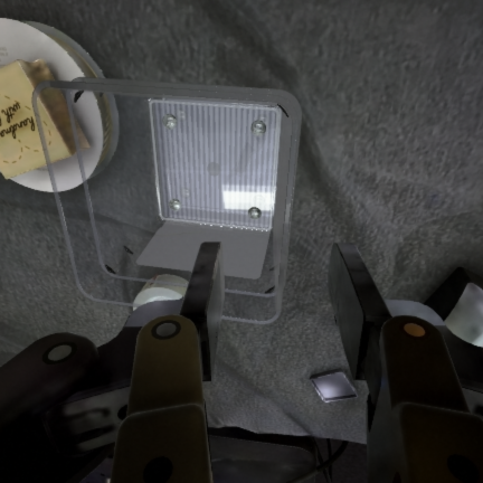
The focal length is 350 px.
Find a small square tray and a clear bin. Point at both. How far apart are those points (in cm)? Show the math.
Small square tray: at (327, 384), depth ≈ 31.2 cm
Clear bin: at (202, 173), depth ≈ 21.1 cm
Difference across the image ≈ 19.3 cm
Depth difference = 31.2 - 21.1 = 10.1 cm
Total distance = sqrt(difference across the image^2 + depth difference^2) = sqrt(19.3^2 + 10.1^2) = 21.8 cm
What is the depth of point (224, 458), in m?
0.40
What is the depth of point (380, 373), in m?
0.07
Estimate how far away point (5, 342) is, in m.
0.35
